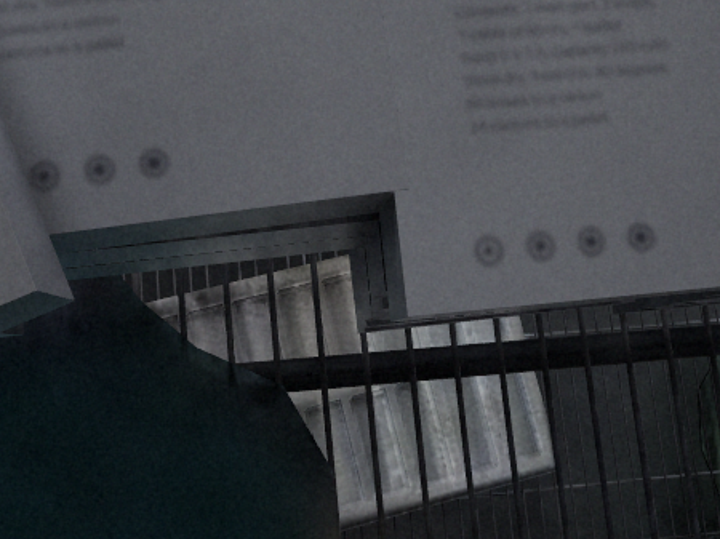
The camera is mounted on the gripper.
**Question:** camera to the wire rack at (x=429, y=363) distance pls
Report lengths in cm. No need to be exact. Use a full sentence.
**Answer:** Relative to the camera, the wire rack at (x=429, y=363) sits at a depth of 36 centimeters.

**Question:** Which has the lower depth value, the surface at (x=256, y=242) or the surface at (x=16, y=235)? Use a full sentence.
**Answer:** Of the surface at (x=256, y=242) and the surface at (x=16, y=235), the camera is closer to the surface at (x=16, y=235).

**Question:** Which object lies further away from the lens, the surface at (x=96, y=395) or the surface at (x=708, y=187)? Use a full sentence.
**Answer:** Of the surface at (x=96, y=395) and the surface at (x=708, y=187), the more remote from the camera is the surface at (x=96, y=395).

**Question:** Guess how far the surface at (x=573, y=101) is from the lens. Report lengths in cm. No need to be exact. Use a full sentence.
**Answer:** Measured from the camera, the surface at (x=573, y=101) is 19 centimeters away.

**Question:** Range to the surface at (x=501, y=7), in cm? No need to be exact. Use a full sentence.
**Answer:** The surface at (x=501, y=7) lies at roughly 19 centimeters from the camera.

